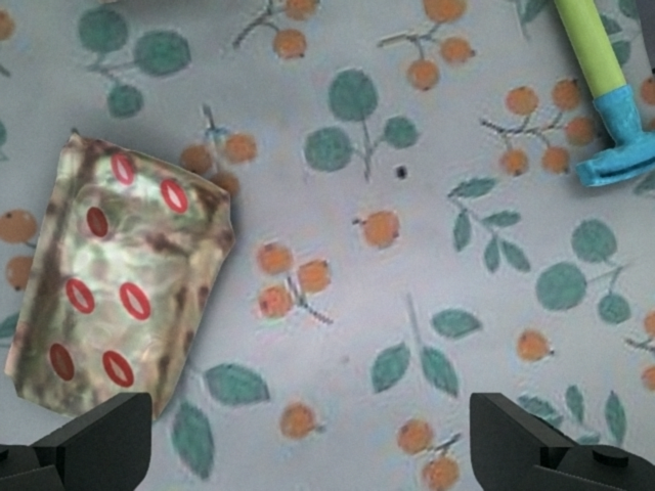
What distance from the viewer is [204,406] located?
0.883 ft

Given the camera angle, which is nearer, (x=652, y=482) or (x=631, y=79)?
(x=652, y=482)

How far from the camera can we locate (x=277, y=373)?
0.273m

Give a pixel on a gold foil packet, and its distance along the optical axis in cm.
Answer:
(150, 282), 23.9 cm

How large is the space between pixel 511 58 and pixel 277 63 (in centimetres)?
16.0

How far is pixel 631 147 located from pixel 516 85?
84 millimetres

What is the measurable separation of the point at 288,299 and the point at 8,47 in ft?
0.793

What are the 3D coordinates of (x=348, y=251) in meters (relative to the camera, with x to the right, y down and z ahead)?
(0.014, 0.004, 0.277)

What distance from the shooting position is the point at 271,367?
0.894 feet

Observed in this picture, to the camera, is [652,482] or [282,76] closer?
[652,482]

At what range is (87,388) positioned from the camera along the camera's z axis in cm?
23.5

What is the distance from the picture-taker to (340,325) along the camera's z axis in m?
0.276

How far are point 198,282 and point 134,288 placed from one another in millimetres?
35

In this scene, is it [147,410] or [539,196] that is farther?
[539,196]

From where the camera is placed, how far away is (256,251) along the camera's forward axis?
0.898 ft

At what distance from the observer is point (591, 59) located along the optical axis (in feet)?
0.892

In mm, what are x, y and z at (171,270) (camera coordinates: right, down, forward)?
(-90, 14, 240)

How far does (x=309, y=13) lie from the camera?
280 mm
